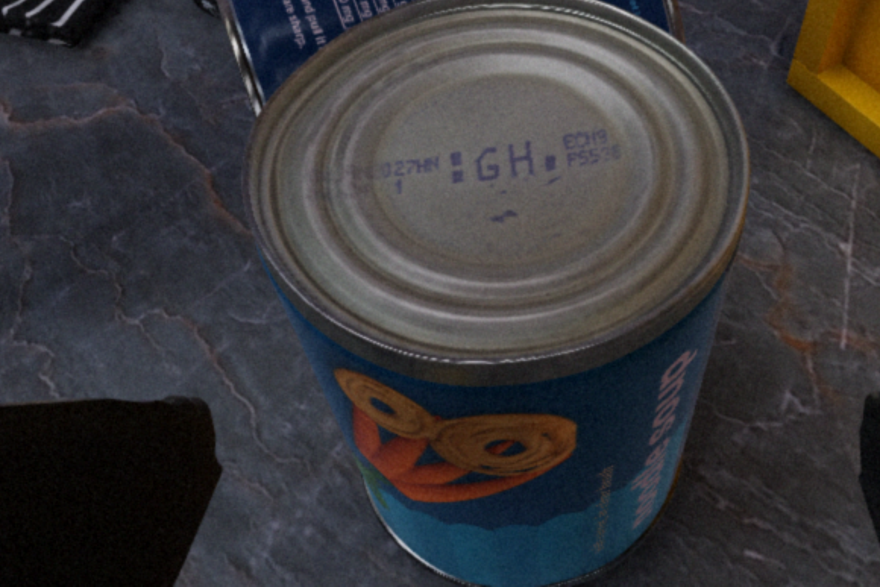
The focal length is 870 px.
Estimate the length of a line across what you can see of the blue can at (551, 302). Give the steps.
Actual size: about 12.8 cm
Endpoints: (416, 0), (652, 529)
Size in pixels = sqrt((652 - 416)^2 + (529 - 0)^2) = 579 px
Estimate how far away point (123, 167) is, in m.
0.29
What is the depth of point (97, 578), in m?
0.09
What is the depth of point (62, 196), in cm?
28.3
